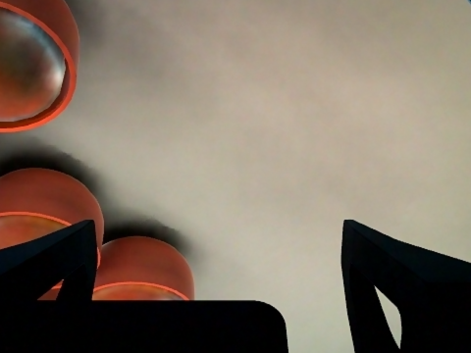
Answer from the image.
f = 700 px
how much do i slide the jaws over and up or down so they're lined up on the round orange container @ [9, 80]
2.7 inches to the left and 1.3 inches up, roughly.
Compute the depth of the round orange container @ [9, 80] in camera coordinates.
Estimated at 8.7 inches.
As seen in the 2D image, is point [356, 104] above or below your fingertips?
Point [356, 104] appears above the fingertips in the 2D image.
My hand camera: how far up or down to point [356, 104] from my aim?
Looks like 0.3 inches up.
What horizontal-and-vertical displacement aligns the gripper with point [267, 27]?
Move 0.6 inches to the right and 1.7 inches up to align with point [267, 27].
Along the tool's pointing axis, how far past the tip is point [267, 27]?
Around 2.9 inches to go.
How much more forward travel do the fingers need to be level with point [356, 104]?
Approximately 3.4 inches.
